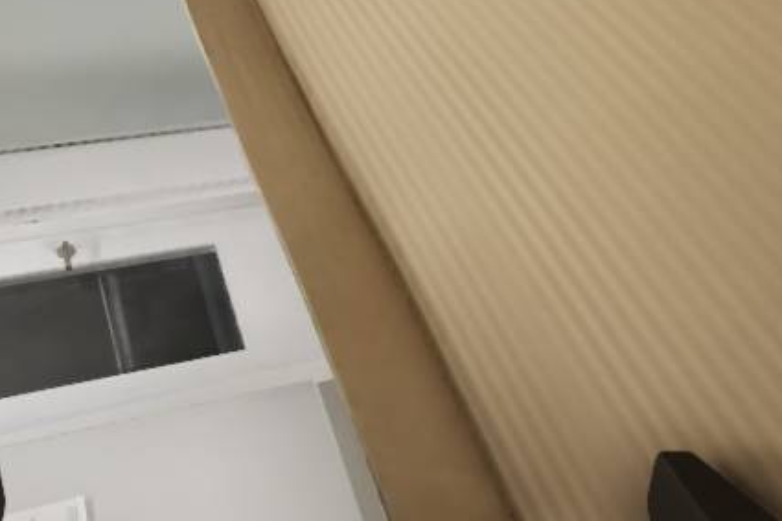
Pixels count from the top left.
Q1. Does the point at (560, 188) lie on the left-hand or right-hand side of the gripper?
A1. right

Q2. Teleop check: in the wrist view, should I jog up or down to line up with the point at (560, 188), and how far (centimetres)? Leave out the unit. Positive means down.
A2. -2.1

